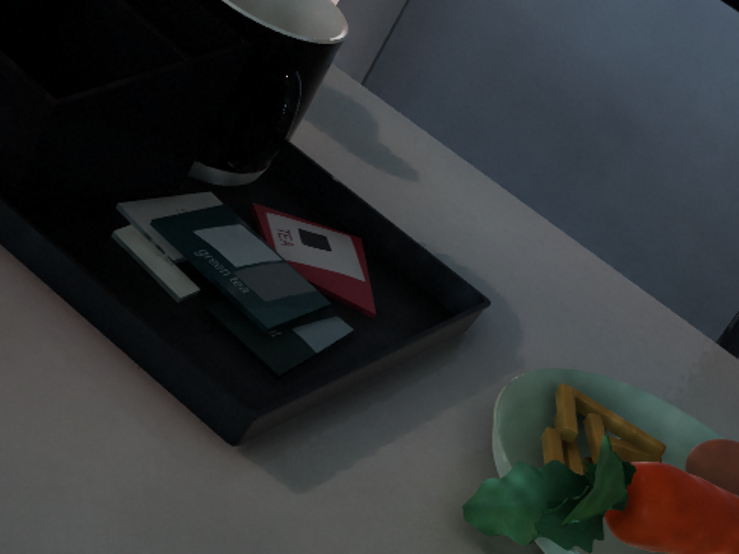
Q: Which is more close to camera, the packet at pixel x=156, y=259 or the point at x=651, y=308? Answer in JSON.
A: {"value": "packet at pixel x=156, y=259"}
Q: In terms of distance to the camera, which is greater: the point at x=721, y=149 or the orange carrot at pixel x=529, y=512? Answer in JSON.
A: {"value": "point at x=721, y=149"}
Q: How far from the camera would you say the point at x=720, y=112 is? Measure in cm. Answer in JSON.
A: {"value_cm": 216.2}
